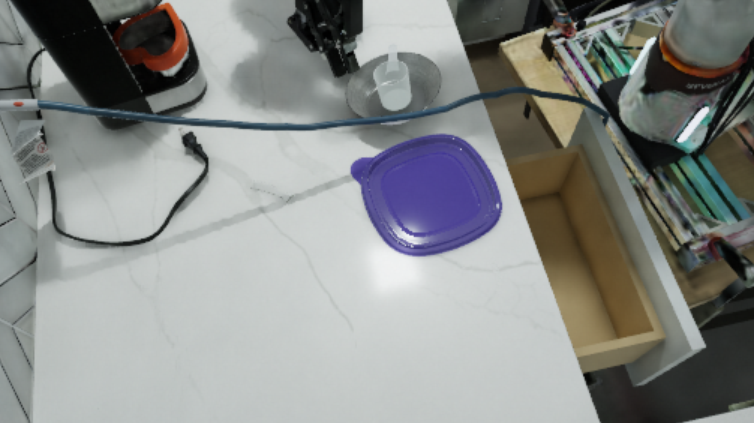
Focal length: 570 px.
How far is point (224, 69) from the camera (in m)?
0.865
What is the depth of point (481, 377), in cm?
66.6
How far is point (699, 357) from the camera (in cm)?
158.0
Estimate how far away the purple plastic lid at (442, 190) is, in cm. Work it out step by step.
Actual size ≈ 17.1 cm
Opposite edges: (370, 218), (490, 172)
Size in pixels = √((490 − 370)² + (218 − 172)²) = 129 px
Depth = focal length × actual size / size in pixels = 570 × 17.1 / 129 = 75.6 cm
